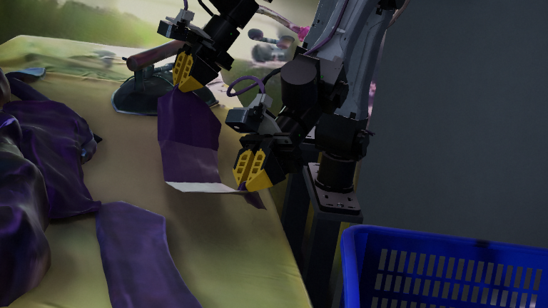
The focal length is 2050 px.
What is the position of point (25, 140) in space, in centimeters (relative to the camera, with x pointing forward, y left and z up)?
(345.4, 41.8, 2.2)

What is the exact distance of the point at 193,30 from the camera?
3.568 m

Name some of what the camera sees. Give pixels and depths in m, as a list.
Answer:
- blue plastic crate (369,244): 3.460 m
- purple cloth strip (183,130): 3.527 m

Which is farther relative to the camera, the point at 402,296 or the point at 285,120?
the point at 402,296

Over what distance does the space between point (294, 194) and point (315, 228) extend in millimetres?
321

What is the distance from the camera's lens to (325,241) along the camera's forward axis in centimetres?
358.8

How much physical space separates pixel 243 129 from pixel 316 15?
645 mm

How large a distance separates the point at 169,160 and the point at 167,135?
2.66 inches

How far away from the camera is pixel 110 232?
3266 mm

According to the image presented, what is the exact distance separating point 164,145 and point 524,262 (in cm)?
64.2

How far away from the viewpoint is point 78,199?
11.061 feet

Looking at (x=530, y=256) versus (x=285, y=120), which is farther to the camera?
(x=530, y=256)

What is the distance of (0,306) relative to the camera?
2.977m

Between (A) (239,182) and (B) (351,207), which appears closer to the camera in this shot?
(A) (239,182)

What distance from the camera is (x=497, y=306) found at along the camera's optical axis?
11.507 feet

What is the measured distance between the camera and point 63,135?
140.61 inches

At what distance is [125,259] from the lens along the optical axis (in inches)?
125.03

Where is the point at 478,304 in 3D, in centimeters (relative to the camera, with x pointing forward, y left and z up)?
(350.6, -34.9, -25.7)
